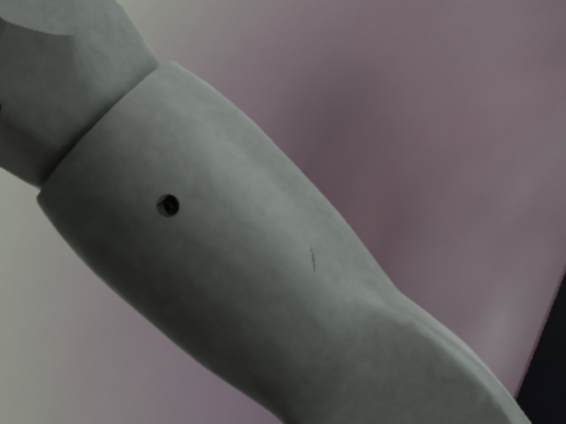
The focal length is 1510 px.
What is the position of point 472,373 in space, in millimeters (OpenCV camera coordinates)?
(87, 74, 690)

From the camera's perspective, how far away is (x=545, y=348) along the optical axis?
1.020 m

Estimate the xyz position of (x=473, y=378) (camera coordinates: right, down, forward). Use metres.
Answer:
(0.087, 0.077, 0.689)

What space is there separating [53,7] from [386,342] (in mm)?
214

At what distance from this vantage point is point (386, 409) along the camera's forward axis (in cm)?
69.2

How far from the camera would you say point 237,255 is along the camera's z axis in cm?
68.6

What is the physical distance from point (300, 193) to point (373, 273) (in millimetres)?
52

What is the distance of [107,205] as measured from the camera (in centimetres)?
69.0

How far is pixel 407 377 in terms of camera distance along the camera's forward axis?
69.1 centimetres

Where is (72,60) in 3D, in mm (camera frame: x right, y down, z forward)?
(-94, -68, 687)

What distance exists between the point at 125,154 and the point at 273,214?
0.072m

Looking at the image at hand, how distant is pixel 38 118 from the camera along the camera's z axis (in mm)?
693

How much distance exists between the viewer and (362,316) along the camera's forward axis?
69.7 centimetres

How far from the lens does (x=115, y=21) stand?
0.712m

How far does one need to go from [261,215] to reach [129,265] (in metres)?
0.065

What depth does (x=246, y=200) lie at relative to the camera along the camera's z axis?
2.267 feet
